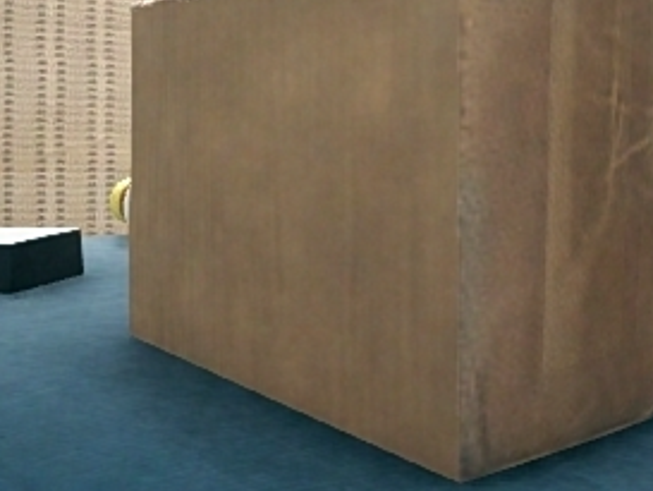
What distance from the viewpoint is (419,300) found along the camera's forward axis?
251 mm

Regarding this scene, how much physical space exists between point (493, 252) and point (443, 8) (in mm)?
71

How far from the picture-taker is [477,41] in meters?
0.229

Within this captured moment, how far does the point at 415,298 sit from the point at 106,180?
1.035m

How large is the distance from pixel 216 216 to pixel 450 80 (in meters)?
0.138

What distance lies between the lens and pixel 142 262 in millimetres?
403

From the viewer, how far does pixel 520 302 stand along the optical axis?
24.6 centimetres

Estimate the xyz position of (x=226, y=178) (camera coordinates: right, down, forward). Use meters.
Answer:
(-0.037, -0.026, 0.333)

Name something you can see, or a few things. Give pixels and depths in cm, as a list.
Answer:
- cardboard box (367,161): 26.6 cm

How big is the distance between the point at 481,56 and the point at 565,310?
3.24 inches

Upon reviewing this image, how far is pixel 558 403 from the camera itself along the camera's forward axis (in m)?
0.262

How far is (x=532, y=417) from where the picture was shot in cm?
25.7

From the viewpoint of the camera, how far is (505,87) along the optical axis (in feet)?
0.767

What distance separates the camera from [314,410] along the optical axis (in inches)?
11.93

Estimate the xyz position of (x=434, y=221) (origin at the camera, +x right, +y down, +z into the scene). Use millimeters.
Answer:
(31, -7, 243)
